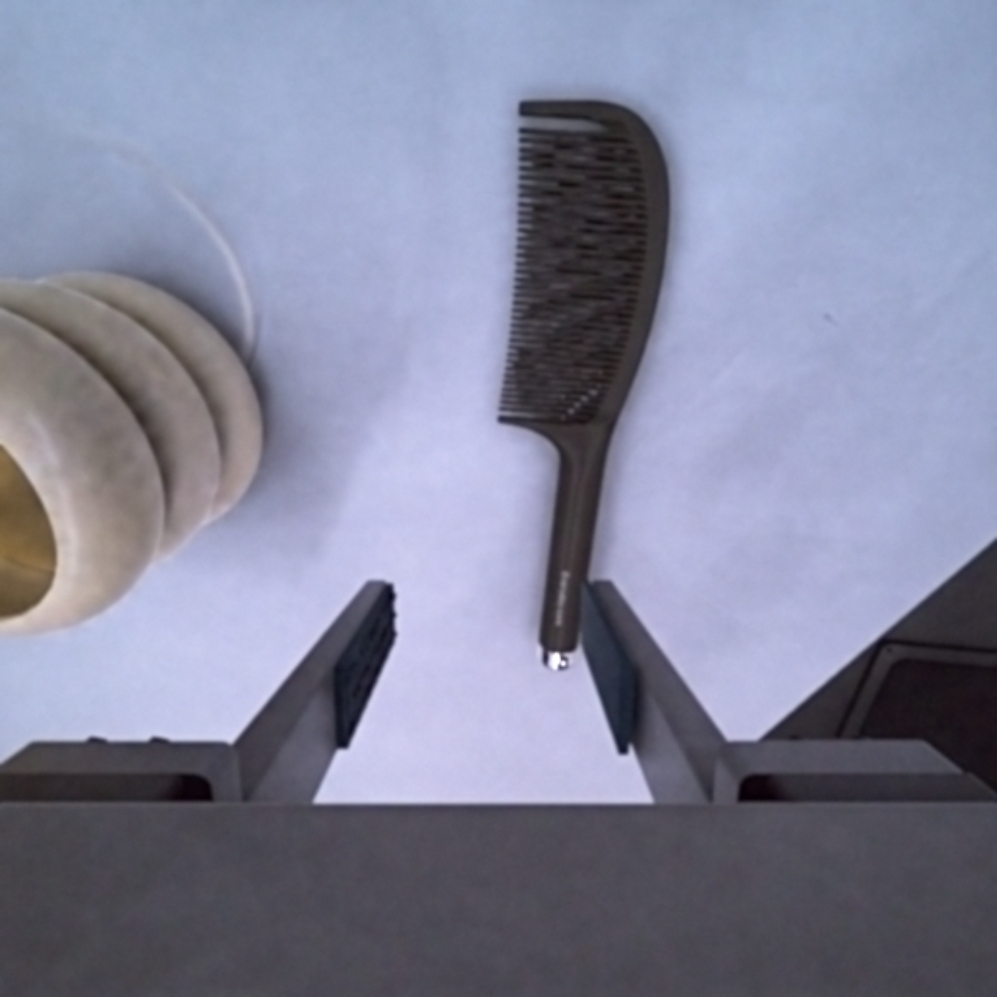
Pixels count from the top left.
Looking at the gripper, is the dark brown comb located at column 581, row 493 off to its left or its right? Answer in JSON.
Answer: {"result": "right"}
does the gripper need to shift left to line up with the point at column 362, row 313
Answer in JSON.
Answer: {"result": true}
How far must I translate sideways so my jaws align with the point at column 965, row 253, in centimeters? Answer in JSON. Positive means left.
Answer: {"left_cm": -15.8}
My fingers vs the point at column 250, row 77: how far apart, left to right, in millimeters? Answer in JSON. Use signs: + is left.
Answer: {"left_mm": 79}
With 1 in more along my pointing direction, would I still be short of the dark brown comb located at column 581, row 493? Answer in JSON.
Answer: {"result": true}
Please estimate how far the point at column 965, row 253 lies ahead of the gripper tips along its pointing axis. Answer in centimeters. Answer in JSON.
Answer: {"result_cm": 3.9}
